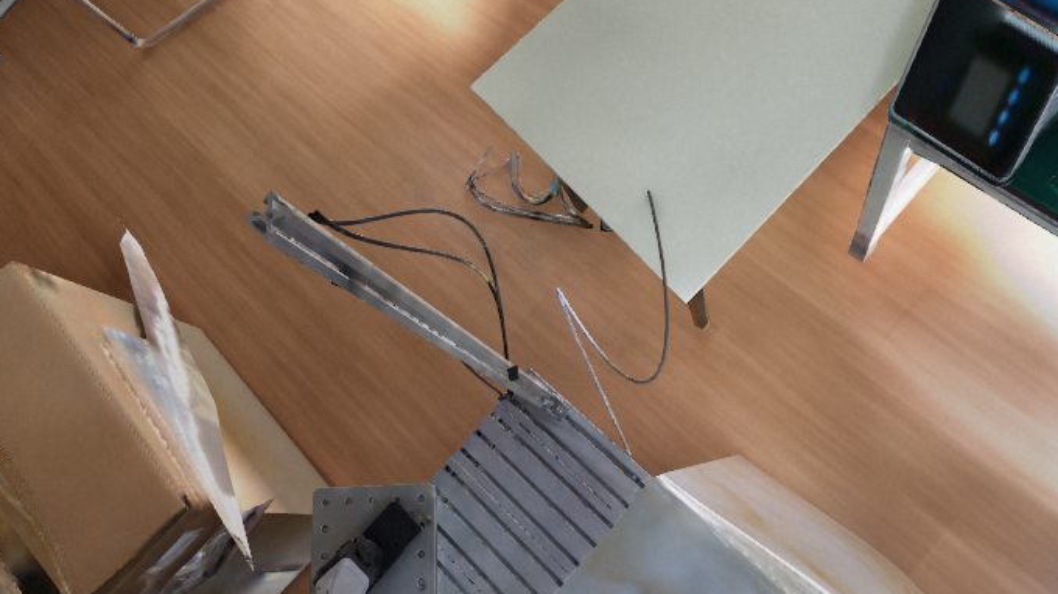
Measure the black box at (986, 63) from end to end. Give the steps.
True size ≈ 26.6 cm
Edges: (940, 152), (1015, 11)
Apparent size = √((1015 - 940)² + (152 - 11)²) = 160 px
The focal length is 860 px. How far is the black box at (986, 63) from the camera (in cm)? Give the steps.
Distance = focal length × true size / apparent size = 860 × 26.6 / 160 = 143.0 cm
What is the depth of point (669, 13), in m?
1.604
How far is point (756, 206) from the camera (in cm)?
145.3
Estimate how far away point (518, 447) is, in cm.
143.2
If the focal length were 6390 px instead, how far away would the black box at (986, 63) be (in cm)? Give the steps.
Distance = focal length × true size / apparent size = 6390 × 26.6 / 160 = 1062.3 cm
